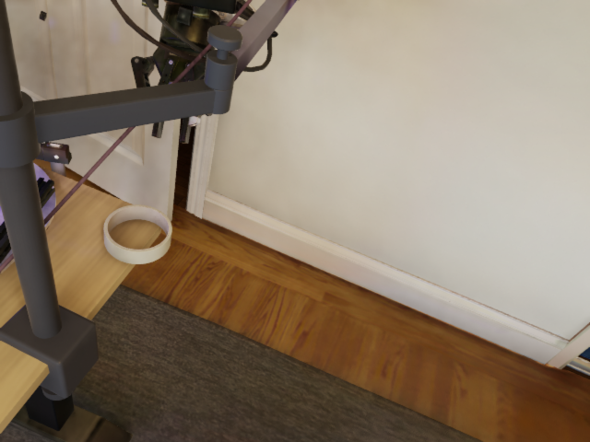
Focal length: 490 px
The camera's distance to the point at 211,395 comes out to one hundred thirty-one centimetres.
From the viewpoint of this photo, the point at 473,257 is one hundred fifty-one centimetres away.
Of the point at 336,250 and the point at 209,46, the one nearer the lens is the point at 209,46.
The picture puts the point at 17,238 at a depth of forty-one centimetres.
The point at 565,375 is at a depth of one hundred sixty-six centimetres.
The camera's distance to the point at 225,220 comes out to one hundred seventy-four centimetres.
